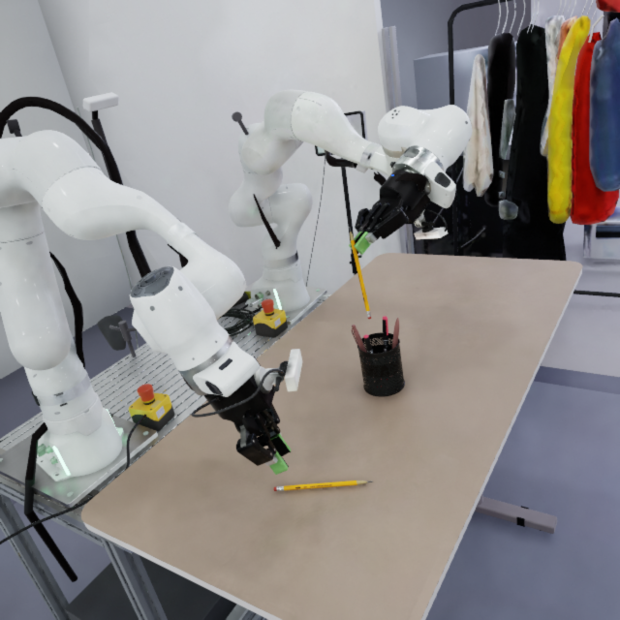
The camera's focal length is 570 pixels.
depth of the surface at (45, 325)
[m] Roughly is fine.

That's 1.0 metres.

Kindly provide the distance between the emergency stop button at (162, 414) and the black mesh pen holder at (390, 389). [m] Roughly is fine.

It comes to 0.6 metres.

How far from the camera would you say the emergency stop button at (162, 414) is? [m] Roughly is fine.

1.4 metres, roughly.

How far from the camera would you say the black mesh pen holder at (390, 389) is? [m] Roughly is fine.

The black mesh pen holder at (390, 389) sits about 1.1 metres away.

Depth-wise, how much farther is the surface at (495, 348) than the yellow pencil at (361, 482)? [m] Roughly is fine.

That's about 0.3 metres.

